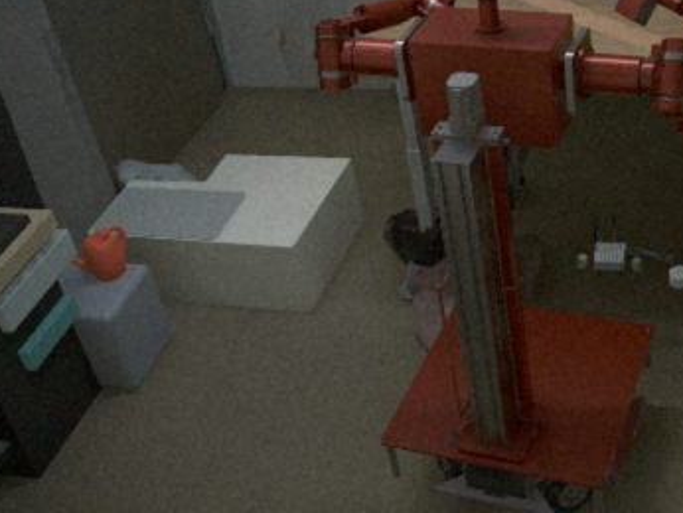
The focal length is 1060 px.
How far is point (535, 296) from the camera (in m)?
3.390
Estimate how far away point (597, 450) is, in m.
2.495
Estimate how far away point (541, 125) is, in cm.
216.7
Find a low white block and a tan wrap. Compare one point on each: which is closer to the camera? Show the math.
Low white block: at (198, 233), depth: about 338.1 cm
Tan wrap: at (632, 34), depth: about 289.3 cm
Comparison: 289.3 < 338.1
Answer: tan wrap
